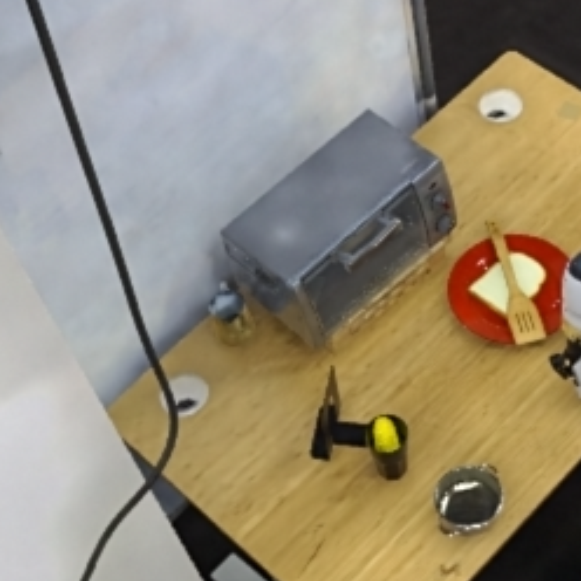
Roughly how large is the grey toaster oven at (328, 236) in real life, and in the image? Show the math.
Physical size ≈ 42.1 cm
Opposite edges: (257, 300), (426, 150)
Apparent size = √((426 - 257)² + (300 - 150)²) = 226 px
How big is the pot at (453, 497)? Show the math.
Physical size ≈ 13.1 cm
Opposite edges: (465, 466), (472, 536)
Apparent size = √((472 - 465)² + (536 - 466)²) = 70 px
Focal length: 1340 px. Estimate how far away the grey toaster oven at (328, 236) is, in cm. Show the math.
Distance = focal length × physical size / apparent size = 1340 × 42.1 / 226 = 249.6 cm
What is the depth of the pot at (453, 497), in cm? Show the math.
Distance = focal length × physical size / apparent size = 1340 × 13.1 / 70 = 250.8 cm
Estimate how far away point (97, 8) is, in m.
2.045
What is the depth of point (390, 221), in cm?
240.9
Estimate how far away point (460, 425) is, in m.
2.487
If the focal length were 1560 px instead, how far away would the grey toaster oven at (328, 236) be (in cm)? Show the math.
Distance = focal length × physical size / apparent size = 1560 × 42.1 / 226 = 290.6 cm
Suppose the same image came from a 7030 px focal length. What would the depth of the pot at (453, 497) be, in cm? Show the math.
Distance = focal length × physical size / apparent size = 7030 × 13.1 / 70 = 1315.6 cm
